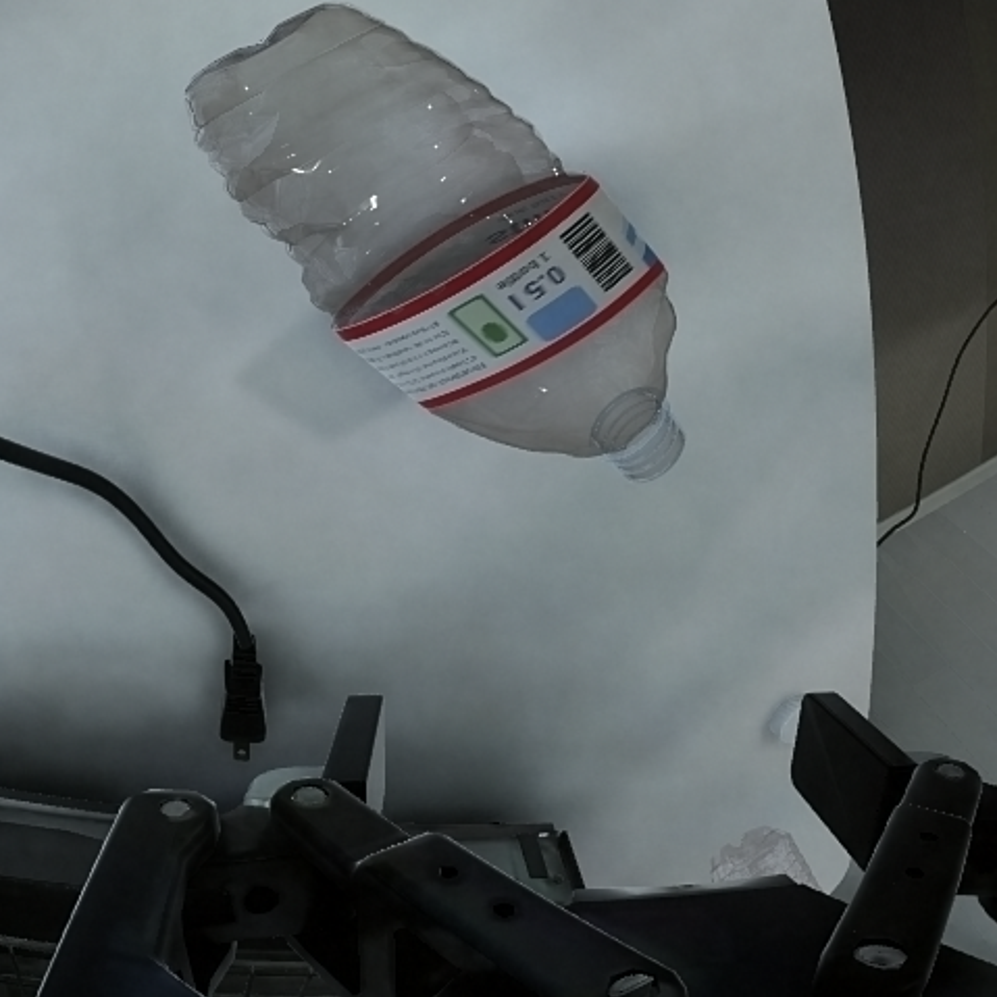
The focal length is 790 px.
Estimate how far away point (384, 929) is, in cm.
8.2
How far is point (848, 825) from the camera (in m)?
0.12
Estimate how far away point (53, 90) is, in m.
0.18
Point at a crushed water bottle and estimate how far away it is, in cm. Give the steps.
Pixel: (550, 359)
Endpoints: (359, 353), (545, 145)
Span in the image = √((545 - 359)² + (353 - 145)²) = 279 px
True span ≈ 7.3 cm
Distance = focal length · true span / span in the image = 790 · 7.3 / 279 = 20.7 cm
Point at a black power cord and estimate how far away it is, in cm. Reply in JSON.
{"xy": [244, 669], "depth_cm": 28.0}
